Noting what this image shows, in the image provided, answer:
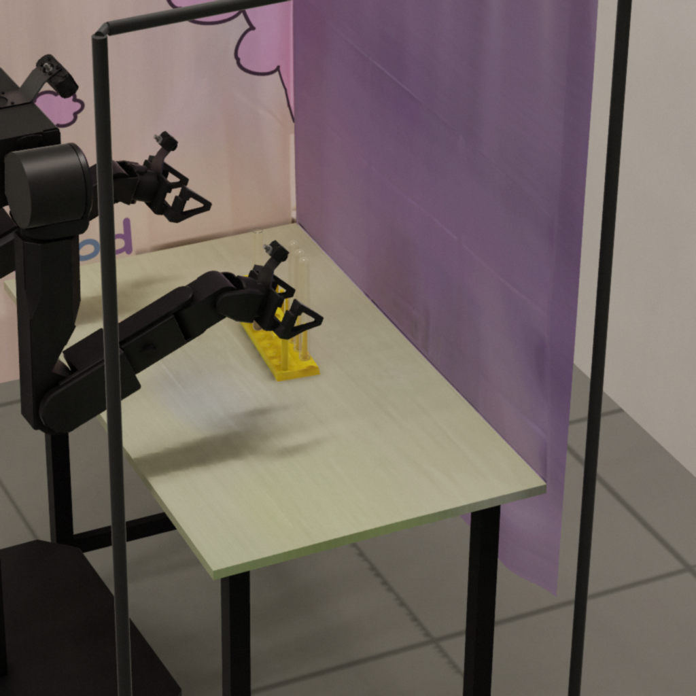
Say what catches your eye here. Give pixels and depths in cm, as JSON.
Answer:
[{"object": "clear empty test tube", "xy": [302, 283], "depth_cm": 446.0}]

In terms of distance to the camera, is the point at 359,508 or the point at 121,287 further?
the point at 121,287

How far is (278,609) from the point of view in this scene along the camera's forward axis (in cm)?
515.0

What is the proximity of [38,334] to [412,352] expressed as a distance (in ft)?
2.771

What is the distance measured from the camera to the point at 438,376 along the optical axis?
452.9 centimetres

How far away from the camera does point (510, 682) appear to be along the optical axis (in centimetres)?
495.3

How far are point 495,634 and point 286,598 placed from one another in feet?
1.428

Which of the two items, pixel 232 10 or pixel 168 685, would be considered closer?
pixel 232 10

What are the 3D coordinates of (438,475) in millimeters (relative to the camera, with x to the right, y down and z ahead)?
(151, 212, 4252)

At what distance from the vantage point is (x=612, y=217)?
393.1cm

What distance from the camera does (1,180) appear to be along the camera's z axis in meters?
3.995

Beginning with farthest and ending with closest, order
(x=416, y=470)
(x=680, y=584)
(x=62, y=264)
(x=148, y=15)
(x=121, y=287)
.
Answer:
(x=680, y=584) > (x=121, y=287) > (x=416, y=470) > (x=62, y=264) > (x=148, y=15)

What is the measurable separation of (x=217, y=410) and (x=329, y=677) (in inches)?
30.79

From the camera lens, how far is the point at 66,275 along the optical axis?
13.090 feet

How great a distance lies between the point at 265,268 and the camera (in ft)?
13.816

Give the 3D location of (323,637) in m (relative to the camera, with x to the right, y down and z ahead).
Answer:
(-0.048, 0.576, 5.070)

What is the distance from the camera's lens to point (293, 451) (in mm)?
4309

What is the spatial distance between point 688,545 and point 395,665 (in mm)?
753
